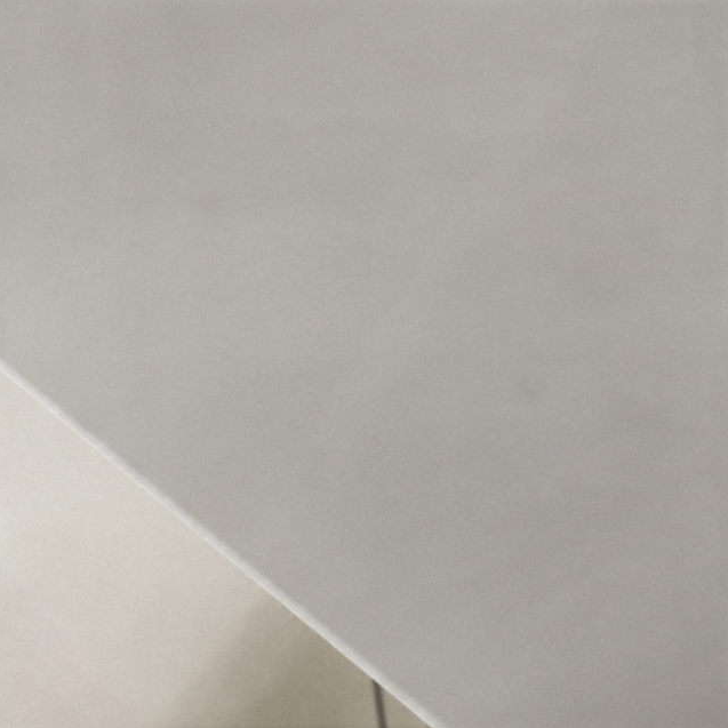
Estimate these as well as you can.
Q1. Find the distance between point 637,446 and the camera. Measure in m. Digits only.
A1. 0.085

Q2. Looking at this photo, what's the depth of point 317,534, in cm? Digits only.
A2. 8.0

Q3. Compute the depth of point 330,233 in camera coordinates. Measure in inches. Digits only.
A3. 3.6

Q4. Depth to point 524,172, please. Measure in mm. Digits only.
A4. 95

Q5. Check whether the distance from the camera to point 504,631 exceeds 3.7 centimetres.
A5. Yes.

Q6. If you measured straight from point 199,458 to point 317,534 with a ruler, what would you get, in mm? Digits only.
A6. 14

